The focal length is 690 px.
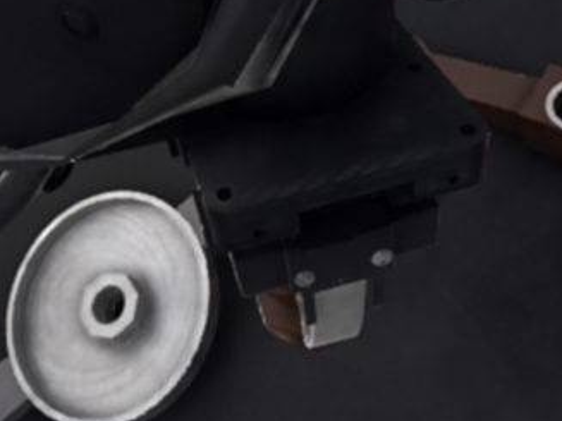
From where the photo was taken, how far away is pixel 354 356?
1.048 ft

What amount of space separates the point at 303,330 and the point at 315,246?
0.261 ft

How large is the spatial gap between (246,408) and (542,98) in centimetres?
18.5

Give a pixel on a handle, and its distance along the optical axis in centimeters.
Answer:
(542, 98), 29.5 centimeters

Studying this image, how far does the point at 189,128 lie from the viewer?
6.47 inches

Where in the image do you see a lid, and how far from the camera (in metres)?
[140,239], 0.355 metres

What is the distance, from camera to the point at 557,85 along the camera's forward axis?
0.966 feet

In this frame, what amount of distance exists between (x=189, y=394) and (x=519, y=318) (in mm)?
151

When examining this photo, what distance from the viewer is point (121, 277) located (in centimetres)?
34.3

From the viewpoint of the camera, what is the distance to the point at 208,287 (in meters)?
0.319

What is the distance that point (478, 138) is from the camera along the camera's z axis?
15.5cm

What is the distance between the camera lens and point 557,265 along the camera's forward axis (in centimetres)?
30.7

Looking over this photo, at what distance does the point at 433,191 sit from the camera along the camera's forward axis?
0.161 meters

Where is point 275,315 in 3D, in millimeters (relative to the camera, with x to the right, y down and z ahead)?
(-3, 37, 252)

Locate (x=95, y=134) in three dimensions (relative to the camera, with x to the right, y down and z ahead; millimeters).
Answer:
(-21, -8, 74)
